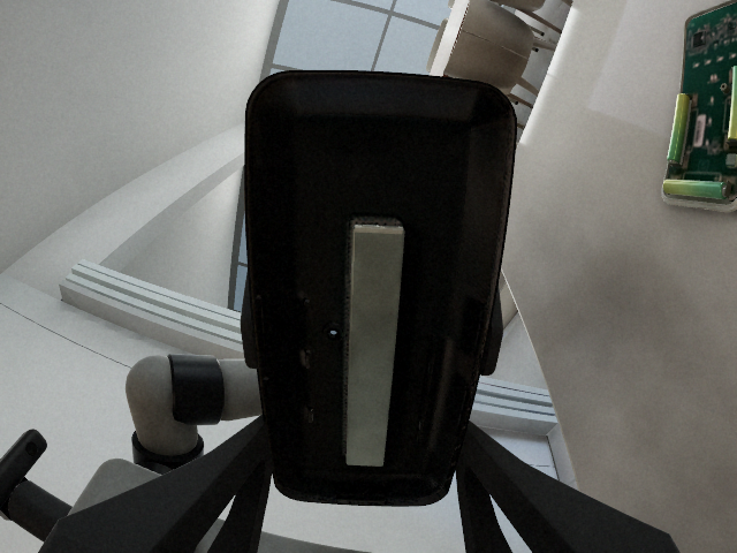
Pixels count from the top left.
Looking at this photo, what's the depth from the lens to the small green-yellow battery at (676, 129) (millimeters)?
139 millimeters
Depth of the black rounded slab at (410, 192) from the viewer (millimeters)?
85 millimeters
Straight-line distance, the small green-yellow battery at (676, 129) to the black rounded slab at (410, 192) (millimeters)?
172 millimeters
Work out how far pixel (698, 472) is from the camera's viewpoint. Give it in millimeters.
93 millimeters
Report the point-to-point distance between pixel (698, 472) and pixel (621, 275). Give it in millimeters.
120 millimeters
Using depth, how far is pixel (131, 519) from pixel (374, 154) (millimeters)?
88 millimeters
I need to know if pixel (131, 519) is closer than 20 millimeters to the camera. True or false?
False
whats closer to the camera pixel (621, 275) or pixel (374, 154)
Pixel (374, 154)
